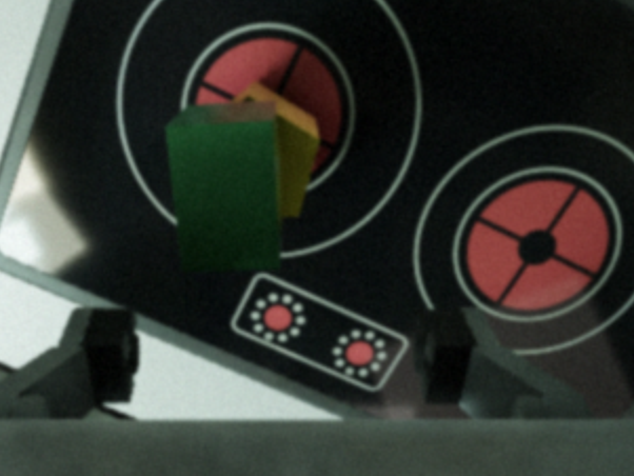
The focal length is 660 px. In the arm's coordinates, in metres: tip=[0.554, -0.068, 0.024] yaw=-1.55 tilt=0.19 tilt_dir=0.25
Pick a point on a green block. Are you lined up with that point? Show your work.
Green block: at (228, 150)
Spot straight below the gripper: (281, 221)
Offset right in the image ≈ -0.013 m
Offset up in the image ≈ 0.042 m
Image right, in the arm's axes = (cos(yaw), sin(yaw)) = (cos(-1.55), sin(-1.55)) = (0.021, -1.000)
Image up, in the arm's axes = (-sin(yaw), cos(yaw)) = (1.000, 0.021)
Move = offset right × image right + offset up × image up = -0.013 × (0.021, -1.000) + 0.042 × (1.000, 0.021) = (0.042, 0.014) m
Target = tip + move = (0.554, -0.068) + (0.042, 0.014) = (0.596, -0.054) m
Distance to move = √(0.042² + 0.014²) = 0.044 m
Lined up (within 0.02 m)? 0.044 ≥ 0.02, so no
